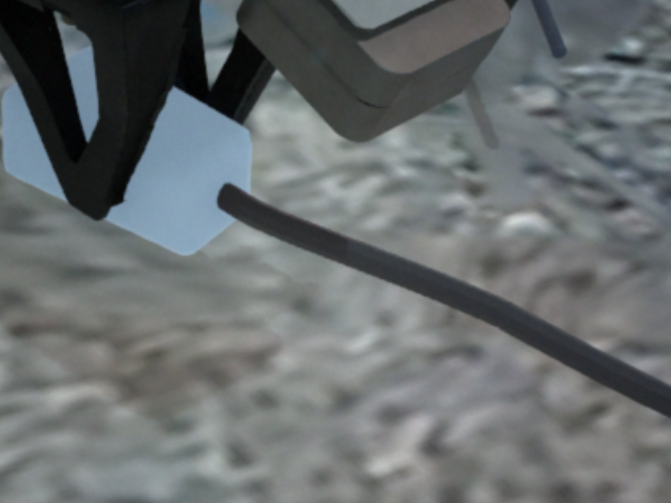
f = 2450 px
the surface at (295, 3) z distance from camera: 49.8 cm
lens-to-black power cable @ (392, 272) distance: 56.4 cm
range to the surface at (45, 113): 57.6 cm
